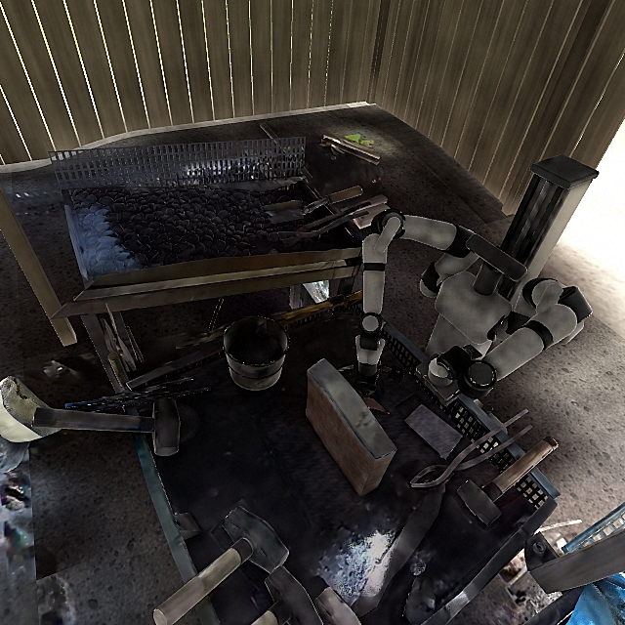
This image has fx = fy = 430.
The club hammer seen at 477,506 is at a depth of 114.6 cm.
Relative to the small dark grey block seen at 185,520, pixel 145,305 is further back by 18.5 cm.
From the lens, the sledgehammer seen at 56,418 is about 105.3 cm away.
Seen from the camera, the large rectangular block seen at 352,438 lies at a depth of 108.4 cm.
